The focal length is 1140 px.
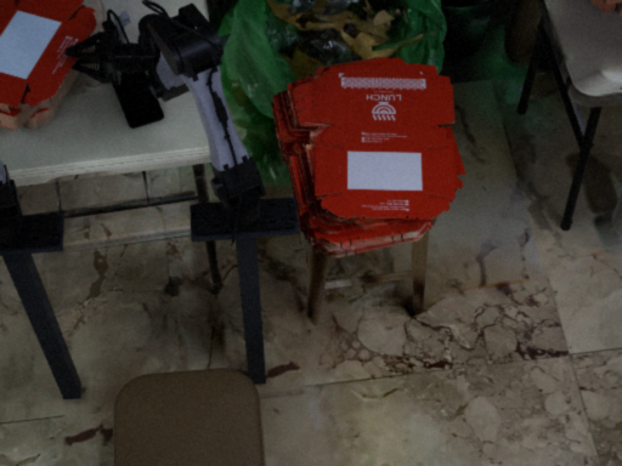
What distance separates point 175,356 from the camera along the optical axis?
289.0 centimetres

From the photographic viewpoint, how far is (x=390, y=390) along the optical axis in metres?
2.84

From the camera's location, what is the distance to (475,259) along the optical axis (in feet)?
9.99

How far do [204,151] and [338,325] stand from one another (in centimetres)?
77.4

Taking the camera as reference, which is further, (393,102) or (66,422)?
(66,422)

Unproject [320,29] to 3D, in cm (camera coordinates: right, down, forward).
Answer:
(2.4, -54.0, 302.5)

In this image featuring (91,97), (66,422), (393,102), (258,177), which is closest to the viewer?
(258,177)

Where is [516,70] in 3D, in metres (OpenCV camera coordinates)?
(0.611, -0.481, 3.383)

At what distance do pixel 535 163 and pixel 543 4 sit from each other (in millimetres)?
711

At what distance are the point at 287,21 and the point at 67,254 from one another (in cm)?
85.4

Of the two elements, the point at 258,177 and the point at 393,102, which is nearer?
the point at 258,177

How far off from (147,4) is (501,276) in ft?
4.64

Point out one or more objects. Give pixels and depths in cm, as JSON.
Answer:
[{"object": "stool", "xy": [314, 312], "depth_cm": 288.7}, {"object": "flattened box", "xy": [386, 157], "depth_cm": 251.3}]

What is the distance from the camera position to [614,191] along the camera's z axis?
3.16 meters

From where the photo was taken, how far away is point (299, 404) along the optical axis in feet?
9.26

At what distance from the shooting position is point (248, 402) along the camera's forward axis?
2371mm

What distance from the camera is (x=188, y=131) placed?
7.739ft

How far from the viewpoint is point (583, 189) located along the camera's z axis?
316.2cm
